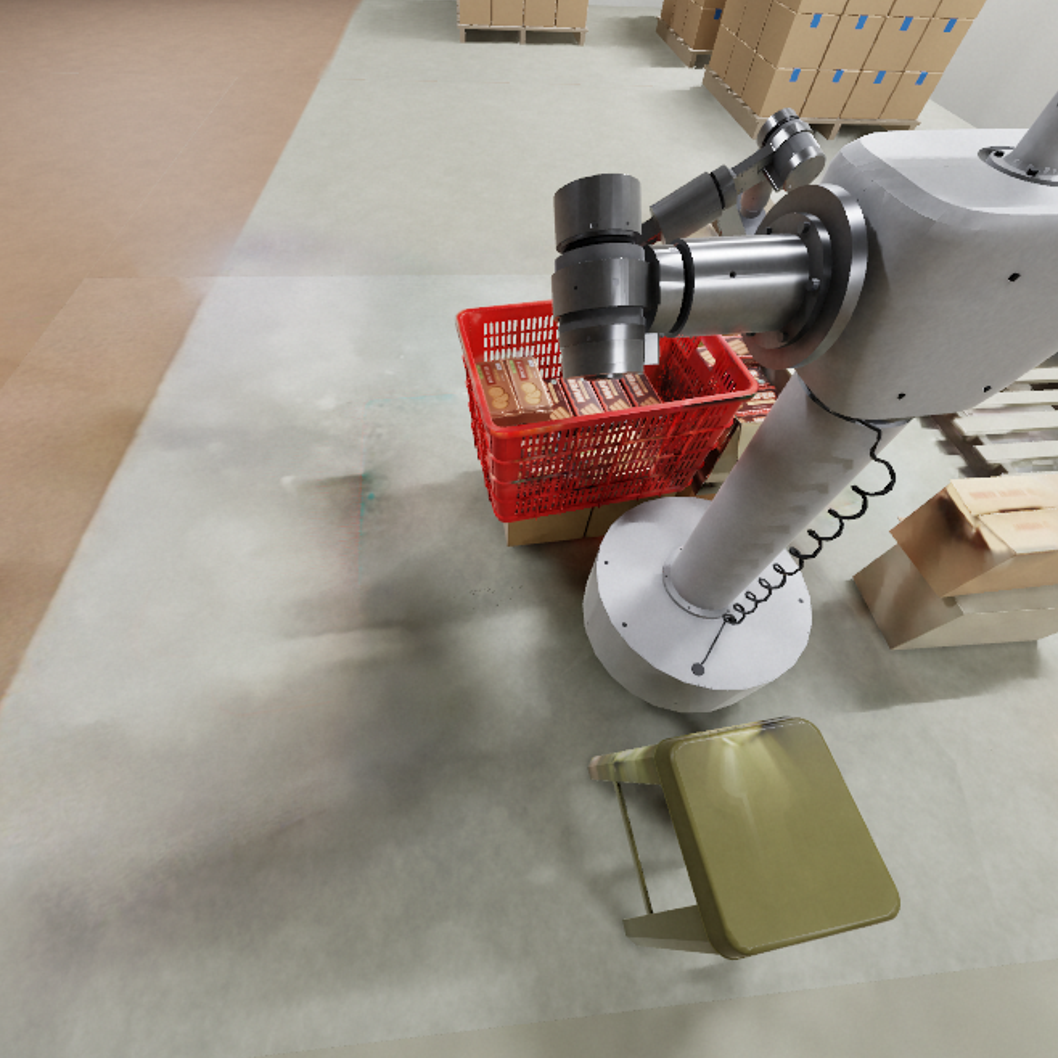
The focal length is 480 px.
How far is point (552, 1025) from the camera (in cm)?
92.3
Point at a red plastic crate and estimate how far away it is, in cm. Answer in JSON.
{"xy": [692, 439], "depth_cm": 116.9}
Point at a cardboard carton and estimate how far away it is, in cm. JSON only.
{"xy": [1010, 611], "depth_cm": 116.3}
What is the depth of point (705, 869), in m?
0.689
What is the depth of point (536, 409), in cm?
120.3
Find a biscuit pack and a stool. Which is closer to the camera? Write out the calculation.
Biscuit pack: at (529, 378), depth ≈ 125.8 cm
Stool: at (751, 796), depth ≈ 73.9 cm
Comparison: 73.9 < 125.8
Closer: stool
